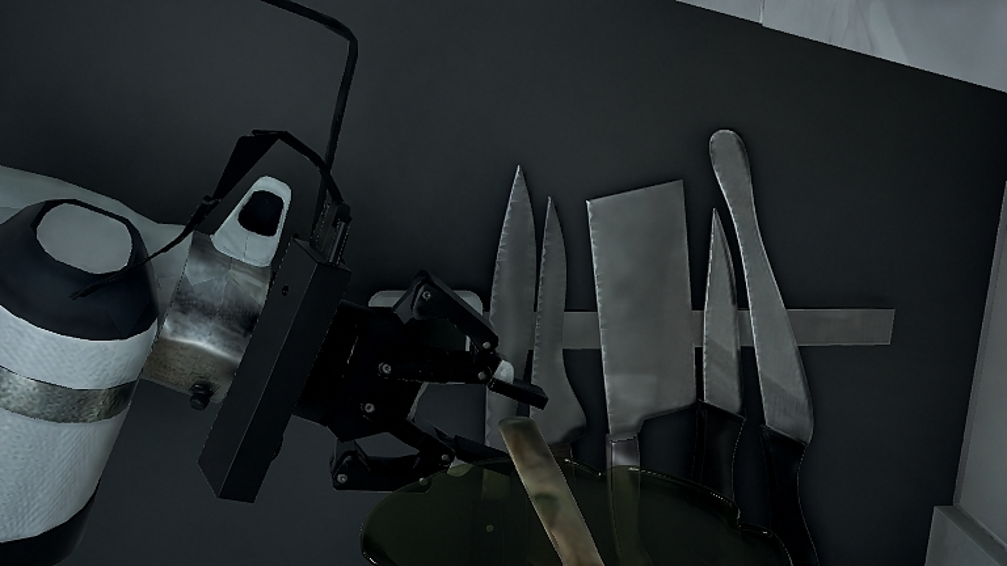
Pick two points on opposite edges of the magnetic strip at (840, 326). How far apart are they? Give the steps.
Actual size ≈ 3.0 cm
Endpoints: (840, 306), (840, 345)
Apparent size = 345 - 306 = 39 px
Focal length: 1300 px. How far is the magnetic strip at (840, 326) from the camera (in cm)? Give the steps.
Depth = focal length * actual size / apparent size = 1300 * 3.0 / 39 = 100.0 cm
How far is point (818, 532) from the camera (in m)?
1.019
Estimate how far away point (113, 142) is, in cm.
83.2
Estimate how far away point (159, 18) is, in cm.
81.5
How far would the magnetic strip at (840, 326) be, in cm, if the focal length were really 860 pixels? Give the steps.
Depth = focal length * actual size / apparent size = 860 * 3.0 / 39 = 66.2 cm
